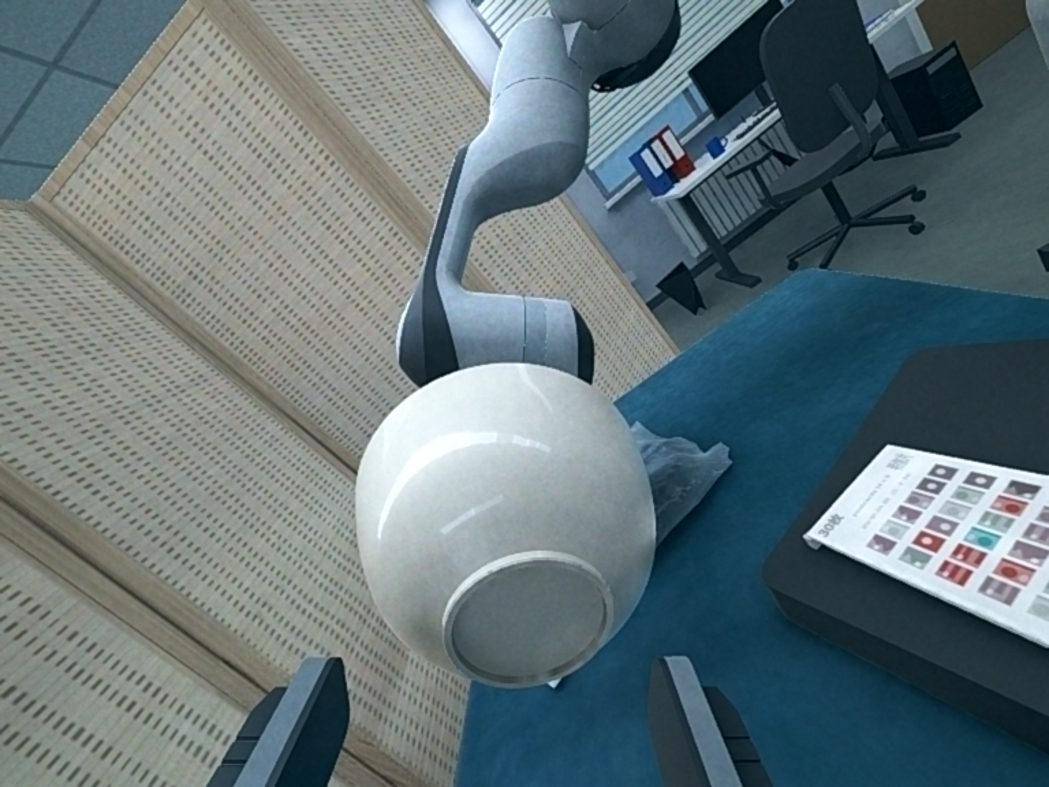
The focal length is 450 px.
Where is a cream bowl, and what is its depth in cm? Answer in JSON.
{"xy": [455, 518], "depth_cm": 12.5}
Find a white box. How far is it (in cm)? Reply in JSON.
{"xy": [952, 529], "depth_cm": 27.1}
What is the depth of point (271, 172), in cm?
81.8
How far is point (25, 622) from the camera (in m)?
0.462
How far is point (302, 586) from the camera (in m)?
0.757
